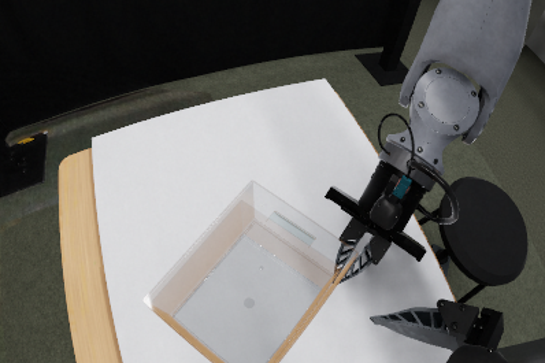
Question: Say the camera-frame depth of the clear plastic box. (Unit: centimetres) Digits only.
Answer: 33.2

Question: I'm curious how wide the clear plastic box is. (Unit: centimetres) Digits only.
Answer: 18.9

